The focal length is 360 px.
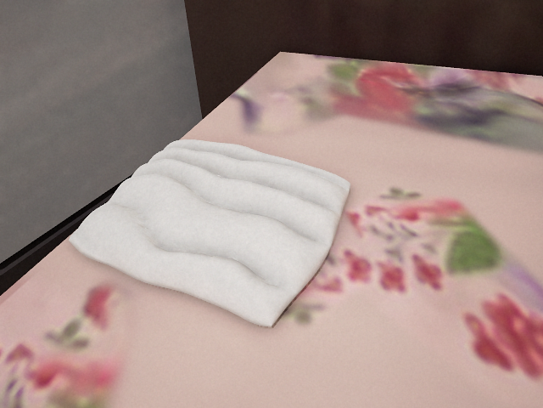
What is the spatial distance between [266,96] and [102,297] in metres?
0.24

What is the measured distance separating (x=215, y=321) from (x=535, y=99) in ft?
1.07

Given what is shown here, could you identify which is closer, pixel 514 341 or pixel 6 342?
pixel 514 341

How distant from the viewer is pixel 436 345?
0.17 meters

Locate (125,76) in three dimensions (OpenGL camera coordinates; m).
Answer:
(-0.177, 0.154, -0.438)

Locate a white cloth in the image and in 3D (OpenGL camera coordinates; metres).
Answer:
(160,231), at (-0.067, -0.017, -0.220)

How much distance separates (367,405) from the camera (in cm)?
15.6

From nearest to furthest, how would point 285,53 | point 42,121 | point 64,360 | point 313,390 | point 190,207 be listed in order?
point 313,390 → point 64,360 → point 190,207 → point 42,121 → point 285,53

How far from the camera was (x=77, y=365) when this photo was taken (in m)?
0.18

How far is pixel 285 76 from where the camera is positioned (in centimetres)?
38.9

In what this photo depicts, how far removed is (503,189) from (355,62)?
22.4cm

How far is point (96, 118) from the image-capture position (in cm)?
41.9

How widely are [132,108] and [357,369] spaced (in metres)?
0.42

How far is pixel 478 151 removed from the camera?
0.27 metres

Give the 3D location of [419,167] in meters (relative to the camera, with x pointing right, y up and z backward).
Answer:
(0.108, 0.026, -0.263)

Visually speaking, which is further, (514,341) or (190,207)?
(190,207)

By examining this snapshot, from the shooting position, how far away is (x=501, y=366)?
162 mm

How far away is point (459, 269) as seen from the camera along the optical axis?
20.0 cm
